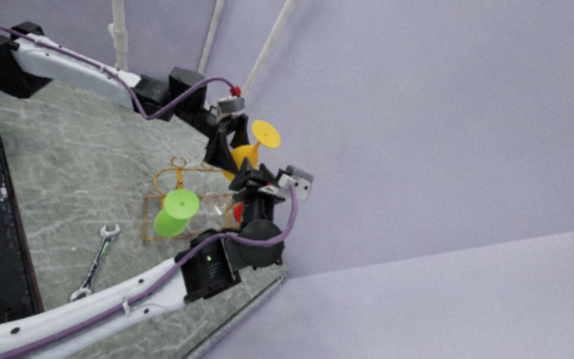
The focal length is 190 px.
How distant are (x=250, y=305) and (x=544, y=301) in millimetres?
786

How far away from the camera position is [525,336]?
0.811ft

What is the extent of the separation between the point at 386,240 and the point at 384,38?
1.800 ft

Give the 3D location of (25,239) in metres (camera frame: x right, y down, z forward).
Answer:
(-0.703, 0.160, 0.506)

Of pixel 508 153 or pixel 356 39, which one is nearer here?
pixel 508 153

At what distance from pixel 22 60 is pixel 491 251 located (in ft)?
3.230

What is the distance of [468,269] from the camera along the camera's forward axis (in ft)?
1.271

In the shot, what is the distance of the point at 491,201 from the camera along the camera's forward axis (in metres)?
0.397

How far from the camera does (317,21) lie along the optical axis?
1.913 feet

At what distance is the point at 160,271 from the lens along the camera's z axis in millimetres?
238

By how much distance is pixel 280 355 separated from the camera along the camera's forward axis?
17.80 inches

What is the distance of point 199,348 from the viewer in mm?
611

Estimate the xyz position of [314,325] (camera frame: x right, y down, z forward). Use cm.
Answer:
(7.2, 38.1, 49.2)

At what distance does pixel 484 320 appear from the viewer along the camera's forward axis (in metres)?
0.289

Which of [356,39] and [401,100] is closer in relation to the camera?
[401,100]

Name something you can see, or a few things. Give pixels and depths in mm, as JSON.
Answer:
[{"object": "clear wine glass", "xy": [216, 206], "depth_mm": 492}, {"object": "gold wine glass rack", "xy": [178, 186], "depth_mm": 464}, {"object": "yellow wine glass", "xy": [273, 138], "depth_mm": 431}, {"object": "green wine glass", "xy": [178, 211], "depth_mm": 436}, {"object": "silver wrench", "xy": [88, 281], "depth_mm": 523}]

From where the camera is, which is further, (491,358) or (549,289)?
(549,289)

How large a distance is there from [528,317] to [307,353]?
0.383 metres
